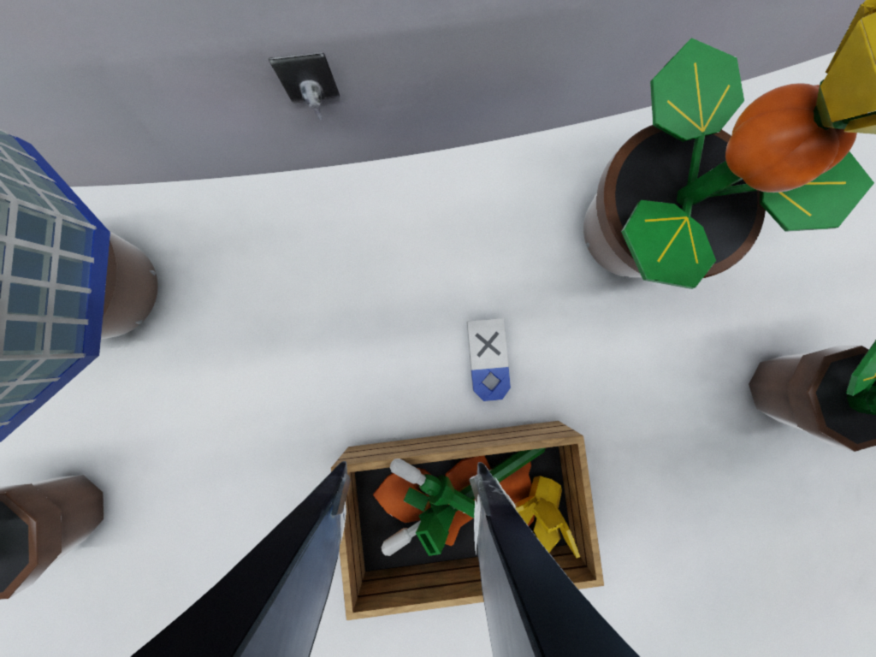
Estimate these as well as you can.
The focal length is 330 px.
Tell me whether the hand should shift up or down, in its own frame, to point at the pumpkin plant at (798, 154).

up

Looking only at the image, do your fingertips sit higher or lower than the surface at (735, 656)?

higher

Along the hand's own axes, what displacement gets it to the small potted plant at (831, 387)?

21.9 centimetres to the right, 1.6 centimetres down, 7.3 centimetres forward

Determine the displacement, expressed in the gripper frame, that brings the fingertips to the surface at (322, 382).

6.7 centimetres to the left, 3.3 centimetres down, 10.8 centimetres forward

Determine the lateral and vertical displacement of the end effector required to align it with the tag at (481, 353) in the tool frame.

3.6 centimetres to the right, 1.5 centimetres down

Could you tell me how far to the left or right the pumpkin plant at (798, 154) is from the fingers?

13.2 centimetres to the right

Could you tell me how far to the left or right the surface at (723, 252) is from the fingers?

15.6 centimetres to the right

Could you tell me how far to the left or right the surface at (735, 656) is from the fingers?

19.7 centimetres to the right

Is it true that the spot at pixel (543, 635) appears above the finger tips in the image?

no

